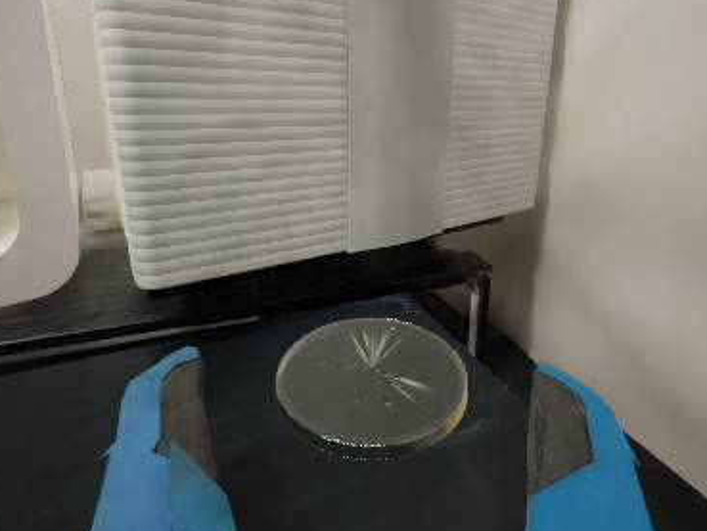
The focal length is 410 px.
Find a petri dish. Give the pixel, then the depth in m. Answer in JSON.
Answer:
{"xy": [393, 393], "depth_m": 0.205}

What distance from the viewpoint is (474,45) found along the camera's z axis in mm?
272

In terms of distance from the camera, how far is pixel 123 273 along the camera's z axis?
359 millimetres

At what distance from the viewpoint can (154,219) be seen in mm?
213

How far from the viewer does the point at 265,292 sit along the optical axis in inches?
12.74

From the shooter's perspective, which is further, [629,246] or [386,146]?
[629,246]

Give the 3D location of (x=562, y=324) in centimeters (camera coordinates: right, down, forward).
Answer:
(20.5, 5.1, 40.4)

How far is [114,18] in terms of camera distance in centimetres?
17.2

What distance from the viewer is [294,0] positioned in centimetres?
20.2

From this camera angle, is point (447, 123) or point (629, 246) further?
point (629, 246)

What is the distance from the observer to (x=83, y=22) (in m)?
0.808

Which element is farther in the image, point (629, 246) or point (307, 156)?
point (629, 246)

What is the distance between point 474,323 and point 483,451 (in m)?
0.212

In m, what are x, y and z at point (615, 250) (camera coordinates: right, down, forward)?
(0.217, -0.017, 0.329)

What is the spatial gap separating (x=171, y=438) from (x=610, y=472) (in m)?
0.104

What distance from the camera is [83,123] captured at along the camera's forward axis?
2.893ft

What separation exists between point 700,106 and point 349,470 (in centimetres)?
30.1

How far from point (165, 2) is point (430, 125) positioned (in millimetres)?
172
